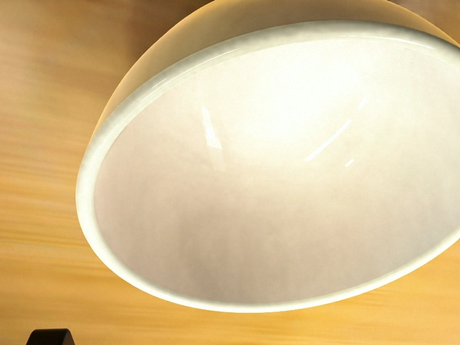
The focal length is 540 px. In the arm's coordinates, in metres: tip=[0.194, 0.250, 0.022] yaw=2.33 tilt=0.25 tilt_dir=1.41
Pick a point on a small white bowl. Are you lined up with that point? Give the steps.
Small white bowl: pixel (239, 216)
Spot straight below the gripper: (237, 61)
Offset right in the picture ≈ -0.005 m
Offset up in the picture ≈ -0.063 m
Picture right, in the arm's axes = (cos(yaw), sin(yaw)) = (cos(2.33), sin(2.33)) = (-0.688, 0.725)
Picture up, in the arm's axes = (-sin(yaw), cos(yaw)) = (-0.725, -0.688)
Move = offset right × picture right + offset up × picture up = -0.005 × (-0.688, 0.725) + (-0.063) × (-0.725, -0.688) = (0.049, 0.040) m
Target = tip + move = (0.194, 0.250) + (0.049, 0.040) = (0.243, 0.290) m
Distance to move = √(0.049² + 0.040²) = 0.063 m
Lined up (within 0.02 m)? 0.063 ≥ 0.02, so no
